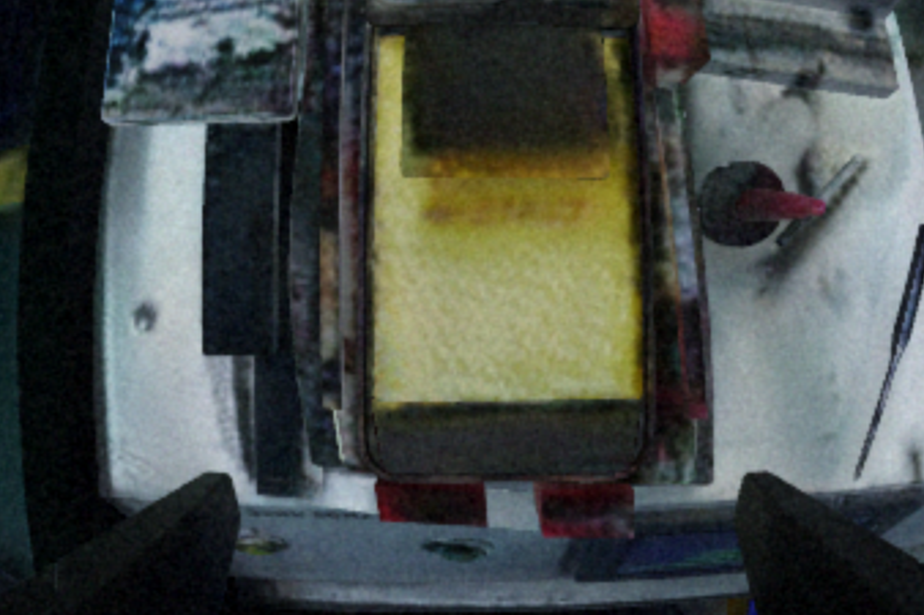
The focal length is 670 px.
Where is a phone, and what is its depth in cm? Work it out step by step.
Pixel: (493, 135)
Opposite edges: (358, 183), (647, 183)
Apparent size = 647 - 358 = 289 px
Actual size ≈ 6.9 cm
Depth = focal length · actual size / apparent size = 670 · 6.9 / 289 = 16.0 cm
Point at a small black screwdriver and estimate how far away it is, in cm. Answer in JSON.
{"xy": [911, 307], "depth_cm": 23.6}
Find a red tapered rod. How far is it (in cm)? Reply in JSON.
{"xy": [753, 203], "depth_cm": 21.3}
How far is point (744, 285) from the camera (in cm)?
24.2
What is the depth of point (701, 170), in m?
0.242
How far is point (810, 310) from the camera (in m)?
0.242
